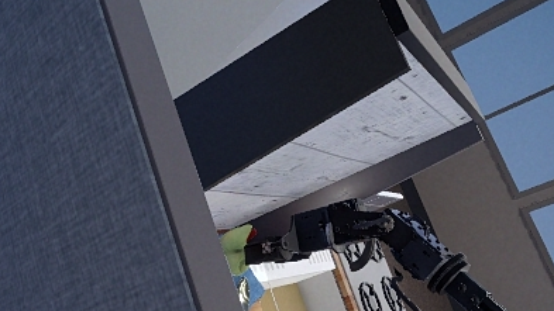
<question>Give the 3D distance separating the spot at (59, 141) and the spot at (143, 135). [cm] No need to be exact.</question>
<answer>Best guess: 6 centimetres.</answer>
<question>What's the camera depth reading for the spot at (171, 251)? [cm] No need to be exact.</question>
<answer>24 centimetres from the camera.</answer>
<question>I need the actual distance from the spot at (171, 251) to the spot at (17, 185), not the on-screen one. [cm] No need to be exact.</question>
<answer>It's about 13 centimetres.</answer>
<question>How far does the spot at (99, 182) lie from the point of view of this shot? [cm] No need to be exact.</question>
<answer>The depth is 27 centimetres.</answer>
